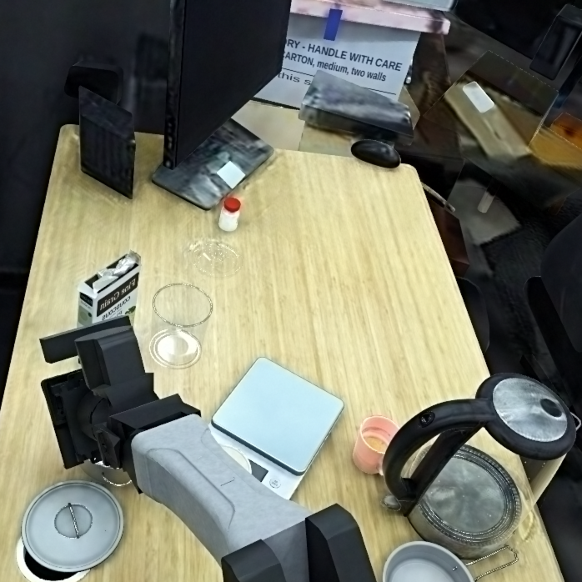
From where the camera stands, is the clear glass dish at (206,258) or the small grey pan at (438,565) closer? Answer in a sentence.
The small grey pan is nearer.

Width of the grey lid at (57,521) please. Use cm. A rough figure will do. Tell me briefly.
Around 12 cm, I'd say.

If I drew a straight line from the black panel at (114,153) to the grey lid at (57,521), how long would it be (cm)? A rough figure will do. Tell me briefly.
~67 cm

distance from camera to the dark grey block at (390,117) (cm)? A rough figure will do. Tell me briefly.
Estimated at 167 cm.

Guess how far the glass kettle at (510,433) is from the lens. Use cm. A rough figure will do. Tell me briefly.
Estimated at 83 cm.

